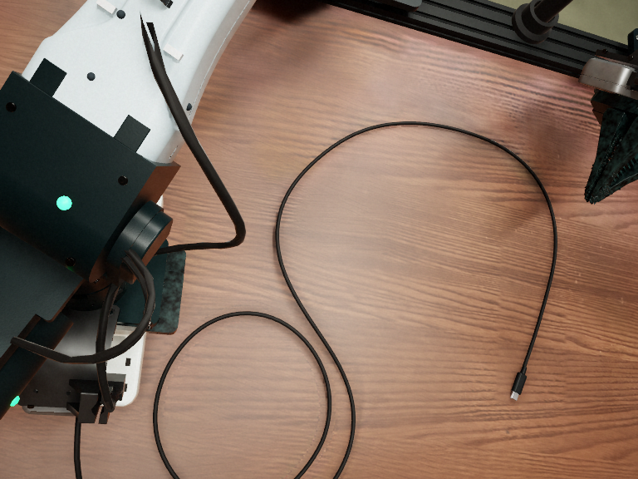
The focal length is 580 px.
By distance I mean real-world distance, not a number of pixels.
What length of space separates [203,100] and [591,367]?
537 mm

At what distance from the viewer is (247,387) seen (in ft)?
1.843

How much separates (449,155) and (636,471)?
1.384 ft

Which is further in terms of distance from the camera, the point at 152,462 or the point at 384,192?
the point at 384,192

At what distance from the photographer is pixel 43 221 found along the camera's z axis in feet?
0.773

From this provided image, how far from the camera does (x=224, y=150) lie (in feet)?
2.005

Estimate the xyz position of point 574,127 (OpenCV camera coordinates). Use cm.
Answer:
(33.3, -14.6, 75.3)

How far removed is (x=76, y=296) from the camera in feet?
1.154

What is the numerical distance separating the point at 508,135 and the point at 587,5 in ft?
4.688

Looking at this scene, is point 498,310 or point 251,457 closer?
point 251,457

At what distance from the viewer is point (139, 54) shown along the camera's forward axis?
0.228 meters

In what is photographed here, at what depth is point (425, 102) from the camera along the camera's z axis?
2.286 feet

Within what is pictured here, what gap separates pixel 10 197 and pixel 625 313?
0.699 metres

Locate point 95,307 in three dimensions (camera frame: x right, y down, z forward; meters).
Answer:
(-0.147, 0.045, 0.381)

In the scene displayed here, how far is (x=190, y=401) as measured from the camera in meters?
0.544

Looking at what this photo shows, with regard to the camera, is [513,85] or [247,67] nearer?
[247,67]

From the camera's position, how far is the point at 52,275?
0.278 meters
